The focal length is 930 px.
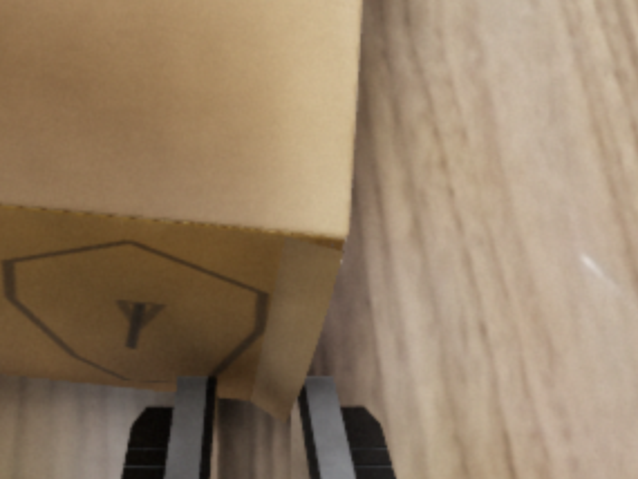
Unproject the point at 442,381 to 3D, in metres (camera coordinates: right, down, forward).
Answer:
(0.025, 0.028, 0.196)

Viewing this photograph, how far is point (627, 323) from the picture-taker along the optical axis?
20.3 centimetres

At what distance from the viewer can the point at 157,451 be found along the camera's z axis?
0.489ft

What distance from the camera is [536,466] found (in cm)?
19.5

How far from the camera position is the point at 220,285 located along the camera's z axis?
0.417ft

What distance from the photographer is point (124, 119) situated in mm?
110

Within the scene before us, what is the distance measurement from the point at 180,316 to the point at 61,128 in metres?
0.041

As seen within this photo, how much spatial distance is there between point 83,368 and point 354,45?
0.088 metres

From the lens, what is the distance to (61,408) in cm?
18.7

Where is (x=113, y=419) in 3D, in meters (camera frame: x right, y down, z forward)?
(-0.041, 0.036, 0.188)

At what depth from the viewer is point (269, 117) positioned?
0.370 feet

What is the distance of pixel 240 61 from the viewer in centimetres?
11.4

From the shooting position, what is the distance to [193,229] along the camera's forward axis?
0.362ft

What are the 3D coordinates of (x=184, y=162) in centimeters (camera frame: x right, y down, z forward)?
(-1.6, -0.9, 11.0)
